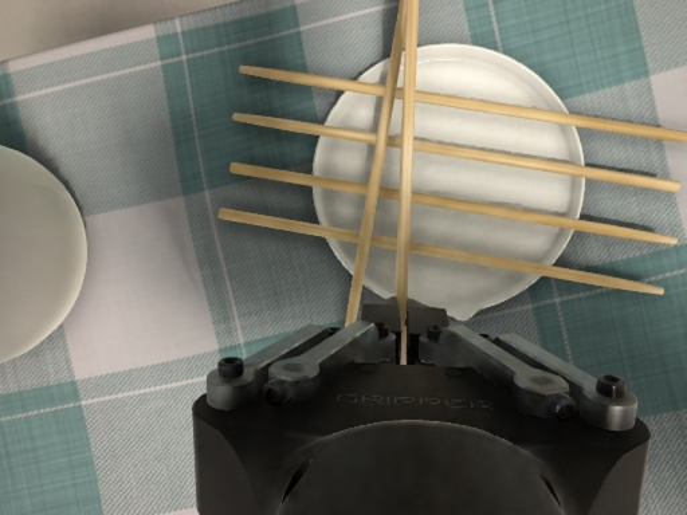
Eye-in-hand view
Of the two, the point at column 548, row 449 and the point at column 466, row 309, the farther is the point at column 466, row 309.
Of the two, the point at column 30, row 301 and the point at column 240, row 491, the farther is the point at column 30, row 301.
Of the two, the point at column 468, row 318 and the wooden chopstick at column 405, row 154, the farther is the point at column 468, row 318.
